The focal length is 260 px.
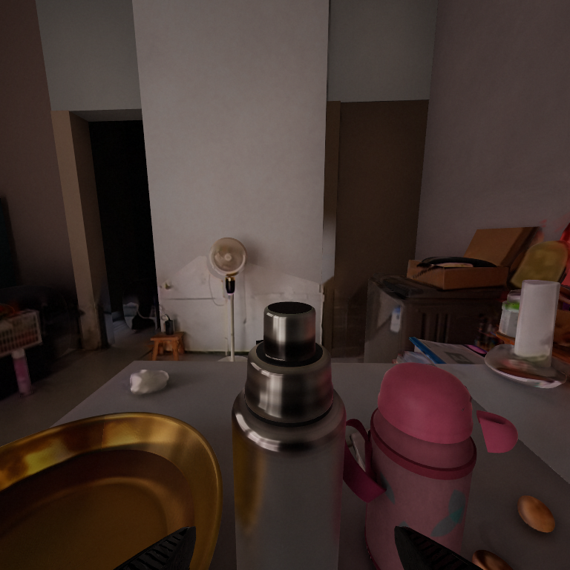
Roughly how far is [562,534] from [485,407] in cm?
23.6

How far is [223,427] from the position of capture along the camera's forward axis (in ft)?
1.51

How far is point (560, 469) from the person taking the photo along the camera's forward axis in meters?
0.38

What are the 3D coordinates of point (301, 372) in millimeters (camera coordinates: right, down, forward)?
(11, 56, 168)

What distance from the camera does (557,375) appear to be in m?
0.59

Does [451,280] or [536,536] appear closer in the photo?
[536,536]

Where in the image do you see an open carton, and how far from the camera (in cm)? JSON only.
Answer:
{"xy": [495, 260], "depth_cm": 117.6}

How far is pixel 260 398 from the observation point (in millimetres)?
174

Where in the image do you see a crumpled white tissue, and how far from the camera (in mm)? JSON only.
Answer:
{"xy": [137, 386], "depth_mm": 542}

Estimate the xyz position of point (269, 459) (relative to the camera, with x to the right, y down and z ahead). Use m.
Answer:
(-0.010, 0.109, 0.164)

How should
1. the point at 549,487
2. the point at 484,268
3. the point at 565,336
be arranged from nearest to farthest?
the point at 549,487
the point at 565,336
the point at 484,268

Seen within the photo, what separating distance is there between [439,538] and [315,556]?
0.12 m

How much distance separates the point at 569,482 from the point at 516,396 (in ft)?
0.71

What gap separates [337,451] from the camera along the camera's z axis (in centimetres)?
17.8

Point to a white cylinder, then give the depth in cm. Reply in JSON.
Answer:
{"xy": [542, 314], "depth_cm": 58.8}

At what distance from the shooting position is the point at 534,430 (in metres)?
0.45

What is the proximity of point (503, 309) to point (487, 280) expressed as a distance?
0.37 metres

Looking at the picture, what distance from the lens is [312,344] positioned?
18.3 cm

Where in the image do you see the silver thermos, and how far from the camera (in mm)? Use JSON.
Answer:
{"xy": [287, 487], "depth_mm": 166}

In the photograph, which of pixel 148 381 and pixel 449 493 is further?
pixel 148 381

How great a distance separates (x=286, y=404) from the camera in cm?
16.8
